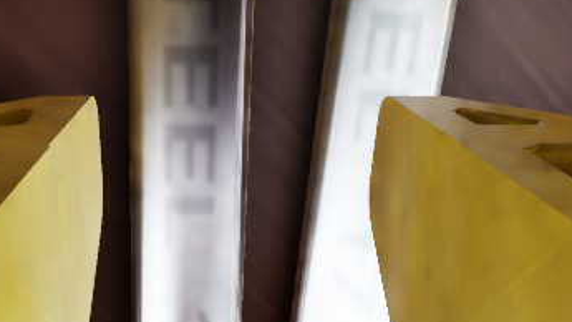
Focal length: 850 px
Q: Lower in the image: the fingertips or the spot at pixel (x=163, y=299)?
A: The spot at pixel (x=163, y=299) is lower in the image.
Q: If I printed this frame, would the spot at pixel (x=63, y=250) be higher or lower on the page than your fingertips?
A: The spot at pixel (x=63, y=250) is lower in the frame.
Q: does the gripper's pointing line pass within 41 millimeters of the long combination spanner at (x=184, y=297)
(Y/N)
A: Y
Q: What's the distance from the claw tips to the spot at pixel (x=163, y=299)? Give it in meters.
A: Estimated at 0.028 meters.
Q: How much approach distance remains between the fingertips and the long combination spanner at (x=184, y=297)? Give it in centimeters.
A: Around 0.5 centimeters to go.
